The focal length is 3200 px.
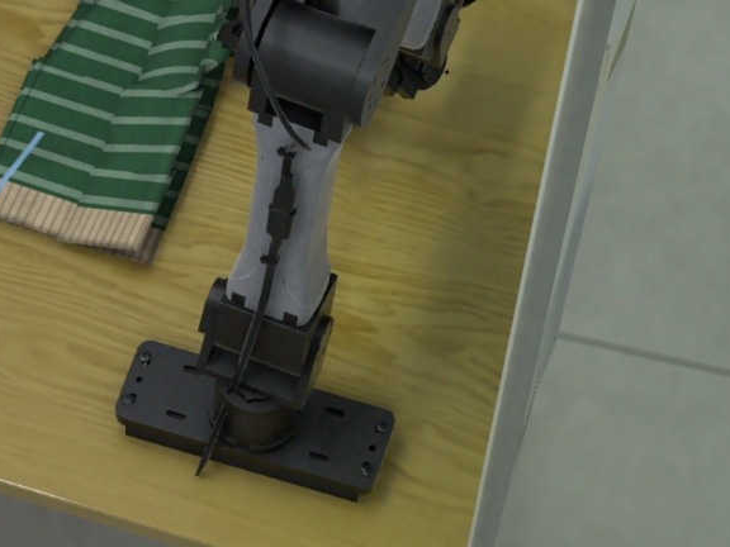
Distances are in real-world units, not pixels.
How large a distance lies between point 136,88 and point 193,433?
319mm

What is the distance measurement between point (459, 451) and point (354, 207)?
0.747 feet

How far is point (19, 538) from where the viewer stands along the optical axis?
314.7 centimetres

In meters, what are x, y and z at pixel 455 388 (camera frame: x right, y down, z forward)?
(0.068, 0.087, 2.415)

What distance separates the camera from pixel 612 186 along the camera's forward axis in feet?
11.186

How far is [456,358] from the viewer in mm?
2429

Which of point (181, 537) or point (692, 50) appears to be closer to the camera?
point (181, 537)

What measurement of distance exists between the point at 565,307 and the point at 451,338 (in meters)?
0.901

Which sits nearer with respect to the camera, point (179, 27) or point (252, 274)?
point (252, 274)

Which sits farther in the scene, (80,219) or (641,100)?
(641,100)

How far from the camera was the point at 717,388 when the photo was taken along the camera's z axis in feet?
10.787

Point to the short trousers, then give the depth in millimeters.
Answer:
(109, 188), 2468 millimeters

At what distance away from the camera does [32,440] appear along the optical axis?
2.369 metres

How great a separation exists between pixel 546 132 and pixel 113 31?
0.355m

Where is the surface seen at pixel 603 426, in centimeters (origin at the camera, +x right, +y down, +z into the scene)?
(24.3, 15.5, 325.6)

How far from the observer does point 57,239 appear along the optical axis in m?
2.454

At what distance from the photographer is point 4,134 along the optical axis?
2.499 meters

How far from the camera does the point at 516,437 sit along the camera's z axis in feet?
6.368
